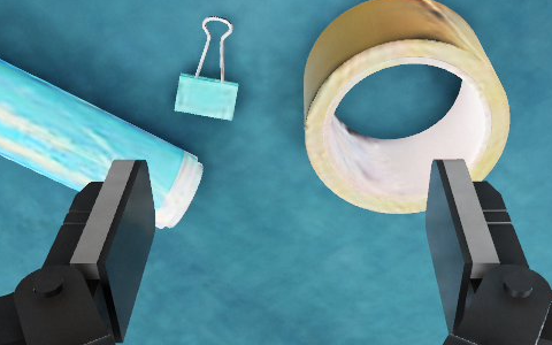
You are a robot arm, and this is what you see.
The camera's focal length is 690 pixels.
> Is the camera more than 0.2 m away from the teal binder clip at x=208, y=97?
Yep
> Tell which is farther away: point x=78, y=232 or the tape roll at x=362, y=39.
The farther one is the tape roll at x=362, y=39.
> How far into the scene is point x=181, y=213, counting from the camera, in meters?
Close to 0.386 m.
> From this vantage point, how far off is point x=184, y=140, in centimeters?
Depth: 41.0 cm.
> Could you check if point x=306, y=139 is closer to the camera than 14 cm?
Nope
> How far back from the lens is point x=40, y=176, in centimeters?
Around 42.8 cm.
